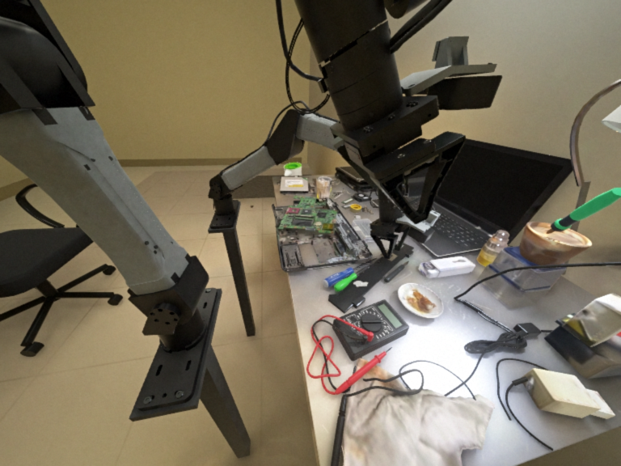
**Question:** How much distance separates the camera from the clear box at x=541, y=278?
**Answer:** 404 mm

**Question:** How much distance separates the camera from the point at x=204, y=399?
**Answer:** 452 mm

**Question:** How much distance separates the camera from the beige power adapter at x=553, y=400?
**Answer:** 280 mm

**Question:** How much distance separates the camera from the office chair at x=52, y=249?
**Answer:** 1029 mm

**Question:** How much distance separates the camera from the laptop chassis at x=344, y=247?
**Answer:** 594 mm

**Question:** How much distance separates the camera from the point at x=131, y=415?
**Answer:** 270 mm

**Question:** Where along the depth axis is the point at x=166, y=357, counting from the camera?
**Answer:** 321 mm

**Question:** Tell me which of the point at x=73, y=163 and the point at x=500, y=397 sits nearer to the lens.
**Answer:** The point at x=73, y=163

